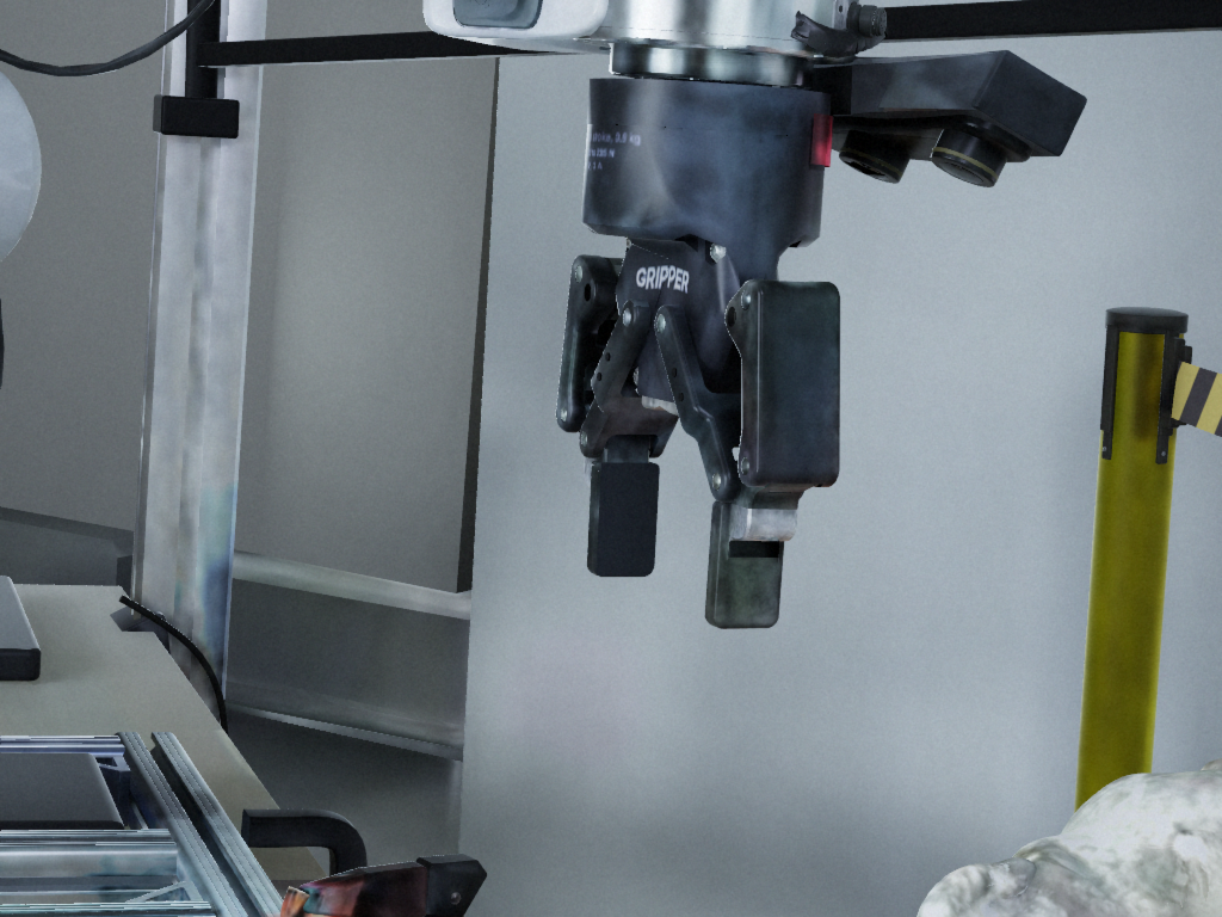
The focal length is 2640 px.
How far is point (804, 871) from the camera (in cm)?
277.3
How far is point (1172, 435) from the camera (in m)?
2.220
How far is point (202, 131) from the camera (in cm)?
203.9
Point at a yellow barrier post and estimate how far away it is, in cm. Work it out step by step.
Position in the image: (1146, 340)
Opposite edges: (1091, 558), (1166, 563)
Apparent size = √((1166 - 1091)² + (563 - 558)²) = 75 px
Actual size ≈ 6.3 cm
Distance from the camera = focal length · actual size / apparent size = 2640 · 6.3 / 75 = 221.8 cm
